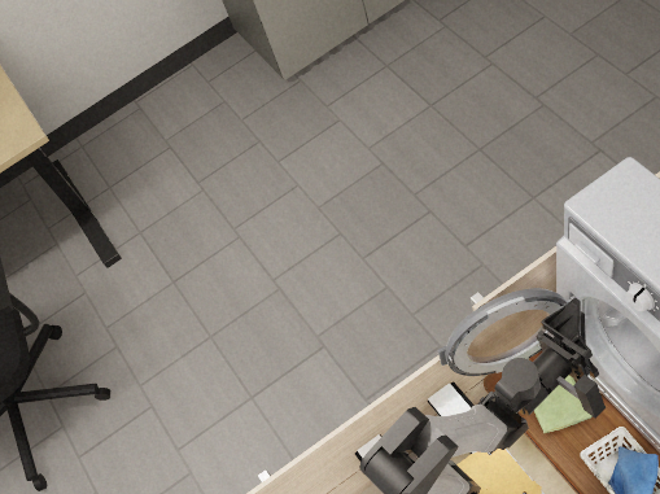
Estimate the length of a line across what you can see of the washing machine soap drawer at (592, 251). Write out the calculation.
Physical size ≈ 10.0 cm
Edges: (569, 231), (613, 270)
Size in the image = √((613 − 569)² + (270 − 231)²) = 59 px
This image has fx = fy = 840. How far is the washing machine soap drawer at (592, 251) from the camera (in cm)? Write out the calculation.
Distance = focal length × physical size / size in the image = 840 × 10.0 / 59 = 142.4 cm
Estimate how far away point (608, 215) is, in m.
1.344
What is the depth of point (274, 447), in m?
2.768
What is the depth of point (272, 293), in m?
3.064
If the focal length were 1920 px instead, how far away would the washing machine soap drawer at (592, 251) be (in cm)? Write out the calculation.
Distance = focal length × physical size / size in the image = 1920 × 10.0 / 59 = 325.4 cm
